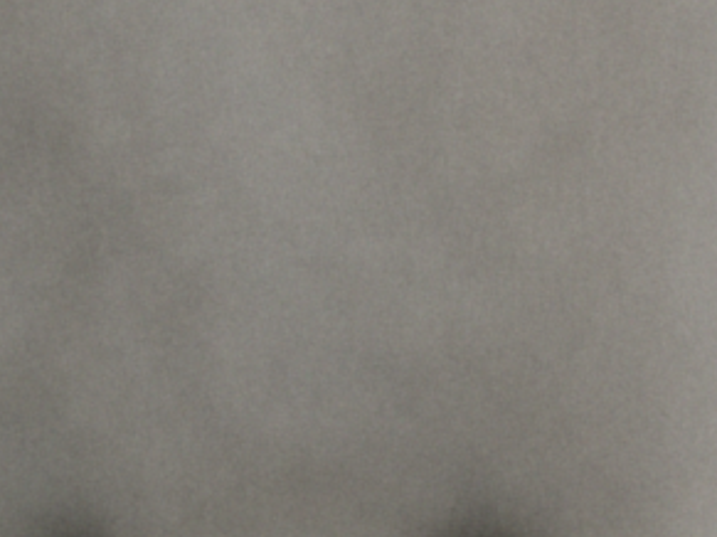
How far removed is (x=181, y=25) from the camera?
136 mm

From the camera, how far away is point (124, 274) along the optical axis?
15.0cm

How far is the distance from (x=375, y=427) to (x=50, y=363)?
0.186ft

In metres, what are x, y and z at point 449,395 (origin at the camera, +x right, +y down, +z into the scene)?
(0.015, 0.022, 0.160)

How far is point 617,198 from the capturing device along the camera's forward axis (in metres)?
0.147

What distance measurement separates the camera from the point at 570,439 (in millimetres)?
163

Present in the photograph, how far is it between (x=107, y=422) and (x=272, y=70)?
68 millimetres

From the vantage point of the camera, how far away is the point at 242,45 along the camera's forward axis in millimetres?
138

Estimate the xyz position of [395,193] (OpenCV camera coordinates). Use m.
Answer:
(0.006, -0.012, 0.147)

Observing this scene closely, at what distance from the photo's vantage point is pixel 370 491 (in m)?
0.167

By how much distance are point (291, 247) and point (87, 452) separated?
0.054m

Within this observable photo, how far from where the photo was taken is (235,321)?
15.4 centimetres

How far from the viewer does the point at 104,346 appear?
0.156 m

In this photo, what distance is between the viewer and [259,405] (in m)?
0.160

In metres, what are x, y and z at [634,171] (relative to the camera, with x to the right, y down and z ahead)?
(0.042, -0.015, 0.145)

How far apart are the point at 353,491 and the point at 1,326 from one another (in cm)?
6.7
